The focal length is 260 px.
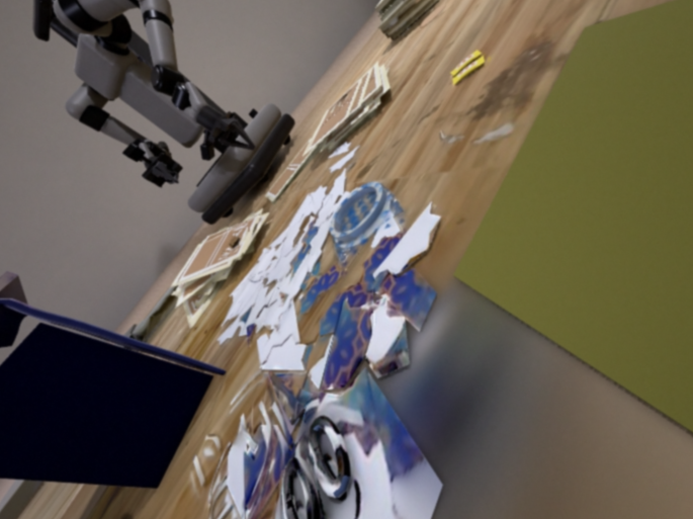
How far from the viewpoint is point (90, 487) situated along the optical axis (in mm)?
552

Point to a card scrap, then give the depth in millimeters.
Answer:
(393, 262), 264 millimeters

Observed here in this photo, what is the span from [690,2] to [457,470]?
1.230ft

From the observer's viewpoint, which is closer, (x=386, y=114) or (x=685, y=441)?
(x=685, y=441)

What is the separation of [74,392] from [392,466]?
1.263 ft

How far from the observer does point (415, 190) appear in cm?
31.0

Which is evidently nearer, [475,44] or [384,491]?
[384,491]

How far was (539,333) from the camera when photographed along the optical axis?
14.8cm

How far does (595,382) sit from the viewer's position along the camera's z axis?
0.122m

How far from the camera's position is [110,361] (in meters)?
0.350

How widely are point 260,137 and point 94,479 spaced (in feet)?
3.519

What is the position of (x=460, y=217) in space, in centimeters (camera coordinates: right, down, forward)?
(10.8, -4.1, 23.6)

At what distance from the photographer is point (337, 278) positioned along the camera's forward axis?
0.324 m

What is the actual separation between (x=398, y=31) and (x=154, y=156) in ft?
3.112

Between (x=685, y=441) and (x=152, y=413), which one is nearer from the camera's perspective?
(x=685, y=441)

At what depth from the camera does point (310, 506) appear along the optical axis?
0.595 ft

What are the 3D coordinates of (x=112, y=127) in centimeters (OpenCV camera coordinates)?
(-94.0, -53.7, 105.0)

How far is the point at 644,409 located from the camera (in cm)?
10.8
